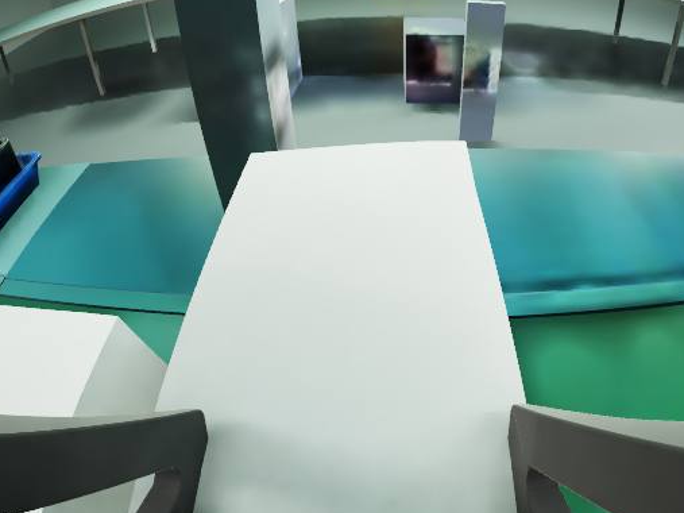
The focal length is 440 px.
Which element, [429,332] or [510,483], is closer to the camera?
[510,483]

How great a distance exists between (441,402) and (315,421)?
0.087ft

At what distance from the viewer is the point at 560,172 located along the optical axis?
0.65 m

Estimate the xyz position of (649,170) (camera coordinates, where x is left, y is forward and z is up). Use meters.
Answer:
(-0.546, 0.637, 0.148)

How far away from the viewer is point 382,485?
7.5 centimetres

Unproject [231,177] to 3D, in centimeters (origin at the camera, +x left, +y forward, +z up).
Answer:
(8.8, 33.6, 6.1)

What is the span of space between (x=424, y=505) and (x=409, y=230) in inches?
3.00

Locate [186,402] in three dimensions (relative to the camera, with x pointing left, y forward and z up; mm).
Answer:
(36, 93, -33)

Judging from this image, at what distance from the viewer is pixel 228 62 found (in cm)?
26.8

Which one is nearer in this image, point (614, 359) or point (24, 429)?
point (24, 429)

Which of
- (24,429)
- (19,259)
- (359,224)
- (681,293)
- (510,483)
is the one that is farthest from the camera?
(19,259)

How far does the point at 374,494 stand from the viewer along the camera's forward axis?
7.4 cm

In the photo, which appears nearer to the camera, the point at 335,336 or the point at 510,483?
the point at 510,483

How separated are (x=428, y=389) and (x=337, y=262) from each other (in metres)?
0.04

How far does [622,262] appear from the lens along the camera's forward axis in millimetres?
499

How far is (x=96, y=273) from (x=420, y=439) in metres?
0.63

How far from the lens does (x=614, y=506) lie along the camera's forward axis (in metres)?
0.04

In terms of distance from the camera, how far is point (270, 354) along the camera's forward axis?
100 millimetres

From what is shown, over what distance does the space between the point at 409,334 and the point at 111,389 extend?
0.10 meters

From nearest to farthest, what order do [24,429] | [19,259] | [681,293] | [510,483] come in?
[24,429] < [510,483] < [681,293] < [19,259]

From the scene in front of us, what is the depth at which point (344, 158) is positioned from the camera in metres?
0.16

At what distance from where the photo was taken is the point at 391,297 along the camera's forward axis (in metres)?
0.11

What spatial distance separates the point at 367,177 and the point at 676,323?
505mm
